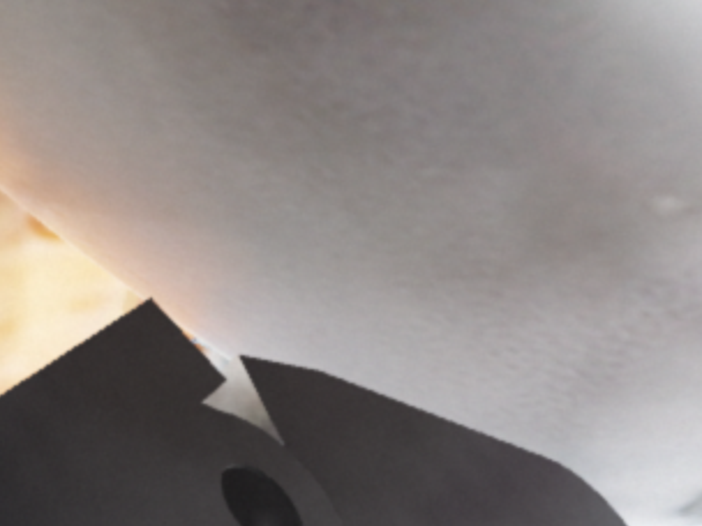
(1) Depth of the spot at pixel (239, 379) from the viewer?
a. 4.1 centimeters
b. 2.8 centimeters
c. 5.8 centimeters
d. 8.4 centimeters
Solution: d. 8.4 centimeters
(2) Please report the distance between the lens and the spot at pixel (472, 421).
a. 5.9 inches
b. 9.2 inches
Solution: a. 5.9 inches
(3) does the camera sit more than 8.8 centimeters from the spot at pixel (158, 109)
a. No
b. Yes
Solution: b. Yes
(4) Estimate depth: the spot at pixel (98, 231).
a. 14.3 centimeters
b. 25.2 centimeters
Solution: a. 14.3 centimeters
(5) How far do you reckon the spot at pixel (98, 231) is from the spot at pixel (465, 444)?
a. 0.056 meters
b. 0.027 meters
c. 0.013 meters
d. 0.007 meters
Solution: a. 0.056 meters
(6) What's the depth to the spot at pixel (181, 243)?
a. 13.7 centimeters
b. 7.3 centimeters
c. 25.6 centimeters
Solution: a. 13.7 centimeters
